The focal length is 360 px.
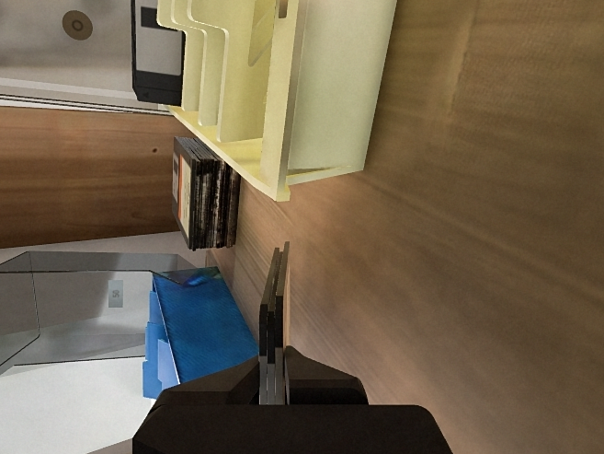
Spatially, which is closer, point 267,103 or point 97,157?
point 267,103

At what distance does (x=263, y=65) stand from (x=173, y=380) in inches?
12.16

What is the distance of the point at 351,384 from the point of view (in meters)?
0.096

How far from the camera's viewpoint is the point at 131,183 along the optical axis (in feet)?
2.312

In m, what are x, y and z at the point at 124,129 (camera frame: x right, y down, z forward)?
(-0.349, -0.194, 0.681)

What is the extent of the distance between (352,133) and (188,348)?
25.0 cm

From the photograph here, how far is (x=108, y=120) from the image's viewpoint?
0.665 m

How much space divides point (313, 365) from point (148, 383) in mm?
335

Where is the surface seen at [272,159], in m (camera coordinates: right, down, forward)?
(-0.011, -0.025, 0.126)

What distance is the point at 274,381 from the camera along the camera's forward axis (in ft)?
0.474

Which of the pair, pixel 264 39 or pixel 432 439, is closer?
pixel 432 439

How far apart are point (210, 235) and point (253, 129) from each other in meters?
0.215

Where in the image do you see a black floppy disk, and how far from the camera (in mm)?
(279, 338), 141 mm

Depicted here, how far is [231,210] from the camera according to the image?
0.351 meters

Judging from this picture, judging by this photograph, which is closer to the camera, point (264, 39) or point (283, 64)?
point (283, 64)

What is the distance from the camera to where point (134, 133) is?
27.21 inches

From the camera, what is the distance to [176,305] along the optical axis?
1.216ft

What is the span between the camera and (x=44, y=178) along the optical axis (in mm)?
634
